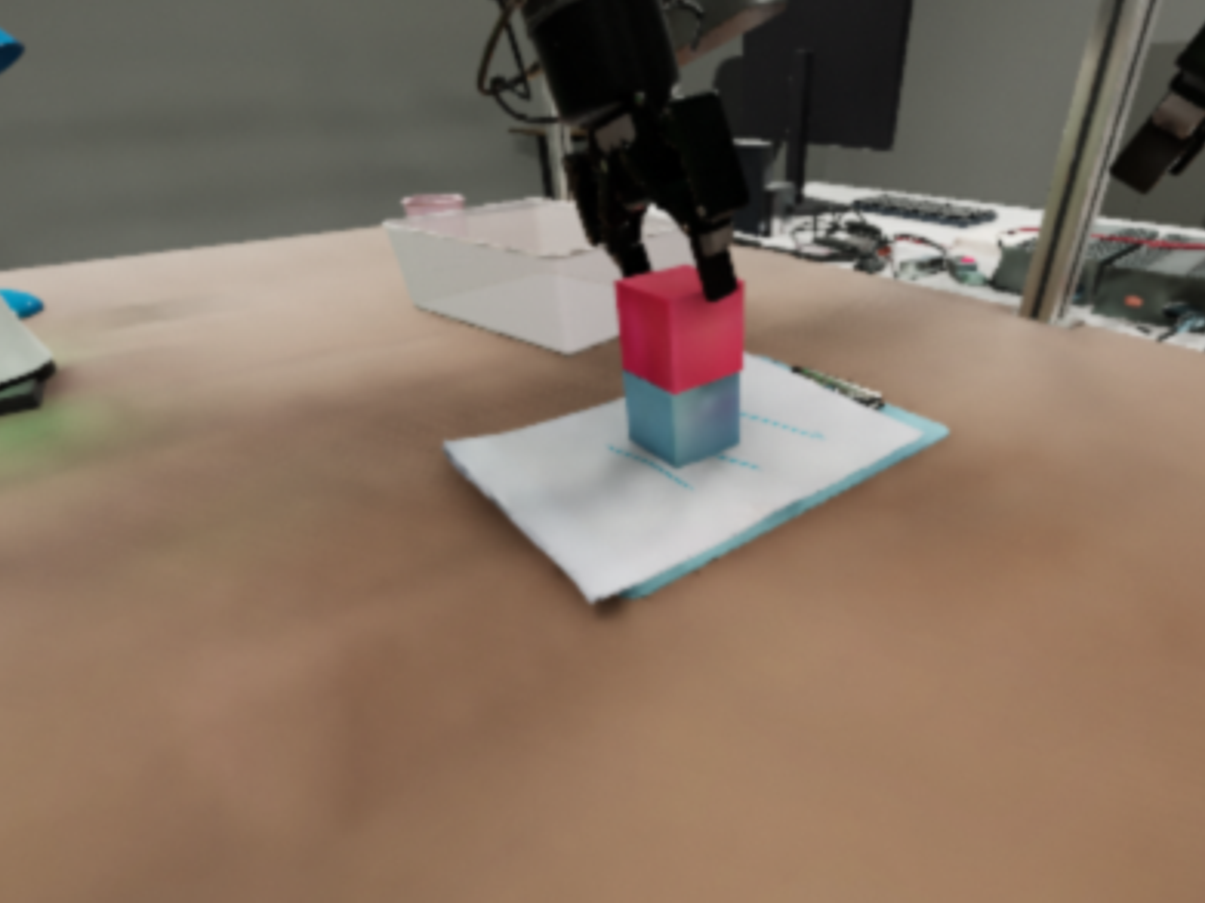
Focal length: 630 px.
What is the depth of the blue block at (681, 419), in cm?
46.4
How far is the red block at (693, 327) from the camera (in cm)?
42.7
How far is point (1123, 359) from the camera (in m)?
0.633
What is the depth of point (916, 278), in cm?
91.9
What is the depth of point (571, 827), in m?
0.237
